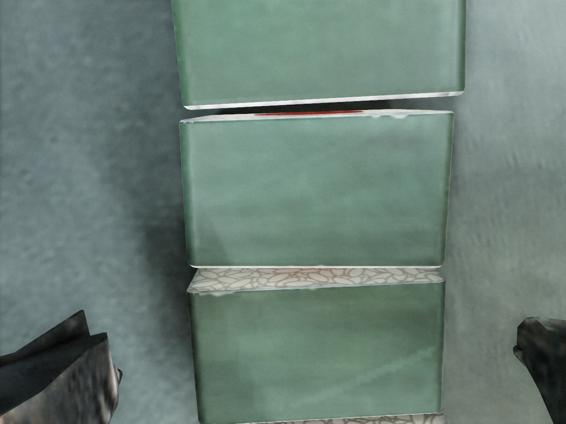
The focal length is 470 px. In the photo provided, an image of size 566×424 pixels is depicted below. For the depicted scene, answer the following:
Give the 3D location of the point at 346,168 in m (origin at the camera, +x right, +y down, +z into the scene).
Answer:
(0.008, -0.006, 0.062)

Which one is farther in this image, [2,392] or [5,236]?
[5,236]

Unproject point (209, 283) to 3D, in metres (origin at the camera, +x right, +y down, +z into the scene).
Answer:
(-0.011, 0.010, 0.069)

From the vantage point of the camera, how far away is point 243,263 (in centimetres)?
6.5

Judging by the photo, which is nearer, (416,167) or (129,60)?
(416,167)

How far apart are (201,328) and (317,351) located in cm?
1.7

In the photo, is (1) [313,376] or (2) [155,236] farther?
(2) [155,236]

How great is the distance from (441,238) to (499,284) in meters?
0.050

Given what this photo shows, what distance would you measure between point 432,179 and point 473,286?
0.172 feet

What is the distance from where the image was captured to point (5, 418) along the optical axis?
0.049m

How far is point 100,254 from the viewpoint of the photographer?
0.103 metres

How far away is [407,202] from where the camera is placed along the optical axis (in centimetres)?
6.4

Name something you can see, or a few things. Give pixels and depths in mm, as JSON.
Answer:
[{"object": "sushi slice", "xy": [317, 185], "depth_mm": 63}]

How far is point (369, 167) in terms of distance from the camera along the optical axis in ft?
0.205

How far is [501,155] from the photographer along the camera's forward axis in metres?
0.099

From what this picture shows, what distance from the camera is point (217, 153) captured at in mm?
62

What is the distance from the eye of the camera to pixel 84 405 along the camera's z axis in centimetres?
6.5
